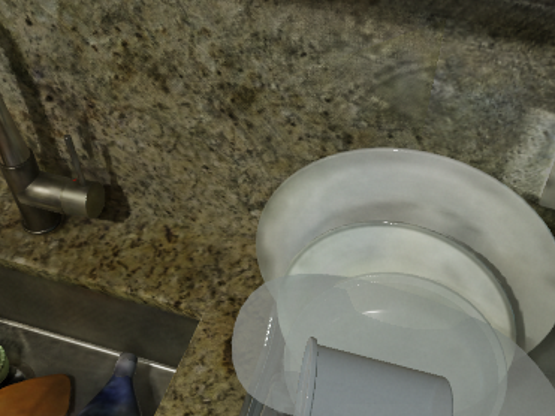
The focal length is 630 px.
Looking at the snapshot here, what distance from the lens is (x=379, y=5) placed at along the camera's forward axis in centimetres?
54.2

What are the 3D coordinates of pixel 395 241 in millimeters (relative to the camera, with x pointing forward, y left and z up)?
(512, -96, -28)

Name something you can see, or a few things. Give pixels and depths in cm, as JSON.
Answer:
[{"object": "translucent bowl", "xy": [448, 310], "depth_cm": 48.7}, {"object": "wooden spatula", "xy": [47, 406], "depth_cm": 79.9}, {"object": "white cup", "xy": [350, 415], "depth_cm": 37.9}]

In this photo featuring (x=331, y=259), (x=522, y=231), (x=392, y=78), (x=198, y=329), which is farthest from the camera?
(x=198, y=329)

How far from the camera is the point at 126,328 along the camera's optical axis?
0.806 meters

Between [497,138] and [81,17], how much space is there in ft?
1.388

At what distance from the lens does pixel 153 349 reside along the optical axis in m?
0.822

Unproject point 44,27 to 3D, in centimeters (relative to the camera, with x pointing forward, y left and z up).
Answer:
(67.2, 24.4, 18.7)

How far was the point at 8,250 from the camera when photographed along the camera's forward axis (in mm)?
793

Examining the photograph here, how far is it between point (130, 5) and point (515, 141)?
0.384 meters

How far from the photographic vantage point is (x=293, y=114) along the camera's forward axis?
0.647m

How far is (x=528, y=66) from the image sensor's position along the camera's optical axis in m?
0.537

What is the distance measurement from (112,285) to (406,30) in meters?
0.442

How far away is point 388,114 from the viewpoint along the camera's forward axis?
61.2 cm

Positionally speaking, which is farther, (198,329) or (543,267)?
(198,329)

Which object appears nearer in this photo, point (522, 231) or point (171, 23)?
point (522, 231)

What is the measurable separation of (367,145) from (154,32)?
238mm

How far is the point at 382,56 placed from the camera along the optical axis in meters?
0.572
